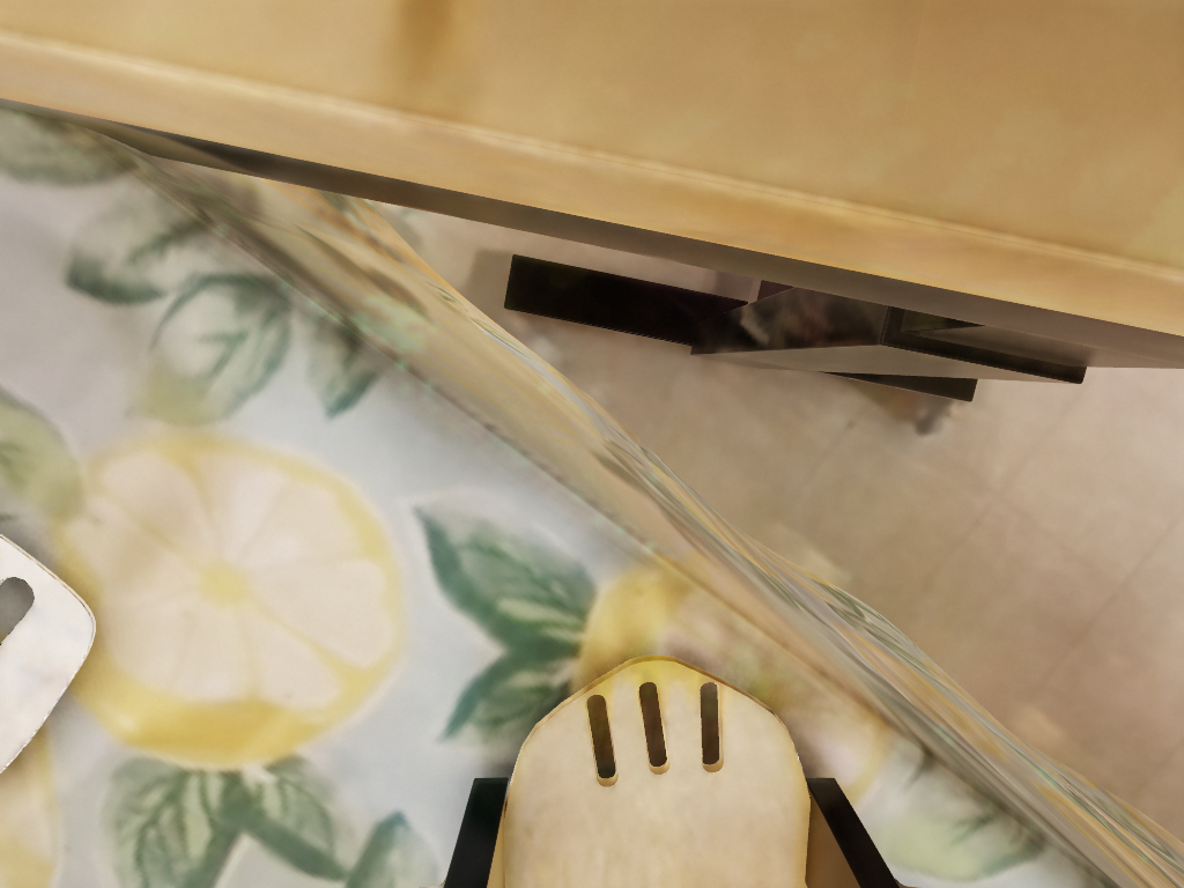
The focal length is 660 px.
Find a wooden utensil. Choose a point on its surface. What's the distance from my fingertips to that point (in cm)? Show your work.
Where the fingertips would meet: at (654, 800), depth ≈ 14.6 cm
Wooden utensil: at (556, 824), depth ≈ 13.4 cm
Forward = object depth - fingertip depth = 13.4 - 14.6 = -1.2 cm
Right of the fingertips ≈ -2.1 cm
Down from the fingertips ≈ -0.1 cm
Straight-line distance = √(forward² + right² + down²) = √((-1.2)² + (-2.1)² + (-0.1)²) = 2.4 cm
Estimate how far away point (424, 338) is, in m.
0.181
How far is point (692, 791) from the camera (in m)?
0.136
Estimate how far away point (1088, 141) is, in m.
0.070
